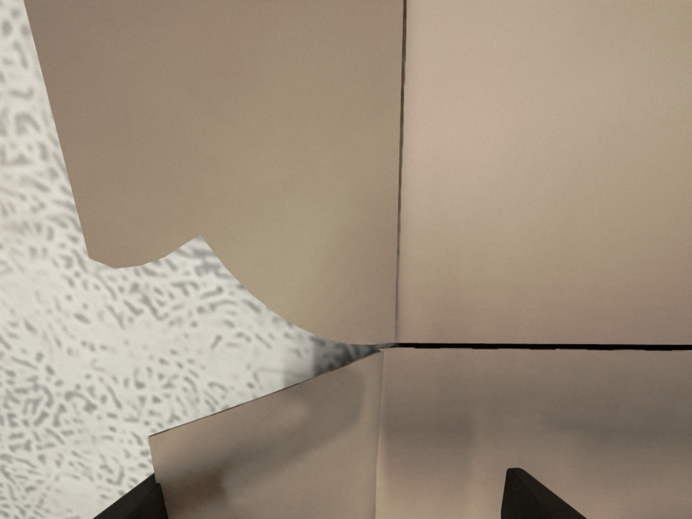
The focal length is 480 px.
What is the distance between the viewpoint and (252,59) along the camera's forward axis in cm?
7.6

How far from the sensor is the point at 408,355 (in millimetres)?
115

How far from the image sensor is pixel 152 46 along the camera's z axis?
6.8cm

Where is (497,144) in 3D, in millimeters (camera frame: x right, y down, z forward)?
(30, -23, 95)

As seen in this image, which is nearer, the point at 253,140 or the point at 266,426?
the point at 253,140

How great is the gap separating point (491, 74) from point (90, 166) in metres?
0.071

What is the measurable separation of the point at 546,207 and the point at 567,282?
0.061ft

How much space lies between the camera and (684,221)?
0.100 m

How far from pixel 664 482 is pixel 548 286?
71mm

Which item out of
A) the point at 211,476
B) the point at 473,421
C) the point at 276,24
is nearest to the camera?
the point at 276,24

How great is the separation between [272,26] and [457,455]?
0.363ft

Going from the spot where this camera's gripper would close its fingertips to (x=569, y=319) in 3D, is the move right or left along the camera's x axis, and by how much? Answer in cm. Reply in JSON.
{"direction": "right", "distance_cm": 5.2}

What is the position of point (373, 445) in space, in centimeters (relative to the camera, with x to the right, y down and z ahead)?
(0.7, 4.9, 12.6)

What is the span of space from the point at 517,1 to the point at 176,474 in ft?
0.355

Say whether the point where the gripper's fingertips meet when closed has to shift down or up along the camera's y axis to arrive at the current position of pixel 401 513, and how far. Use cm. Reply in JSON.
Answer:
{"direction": "down", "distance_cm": 2.4}

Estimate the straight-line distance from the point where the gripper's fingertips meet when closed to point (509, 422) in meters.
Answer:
0.047

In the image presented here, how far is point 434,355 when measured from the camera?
11.4cm

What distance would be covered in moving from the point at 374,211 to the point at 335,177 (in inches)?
0.46

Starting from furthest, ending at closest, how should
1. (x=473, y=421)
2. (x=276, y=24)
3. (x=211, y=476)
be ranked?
1. (x=473, y=421)
2. (x=211, y=476)
3. (x=276, y=24)

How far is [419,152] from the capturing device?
0.096 metres

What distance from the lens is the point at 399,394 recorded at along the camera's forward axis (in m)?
0.119

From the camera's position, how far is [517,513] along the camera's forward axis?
0.306ft

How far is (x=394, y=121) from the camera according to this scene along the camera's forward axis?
3.62 inches

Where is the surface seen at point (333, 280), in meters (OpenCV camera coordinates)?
(-0.003, 0.004, 0.098)

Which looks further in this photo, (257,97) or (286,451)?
(286,451)

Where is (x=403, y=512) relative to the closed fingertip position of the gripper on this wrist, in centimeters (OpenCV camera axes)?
(1.7, 2.4, 3.6)

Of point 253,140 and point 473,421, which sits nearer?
point 253,140
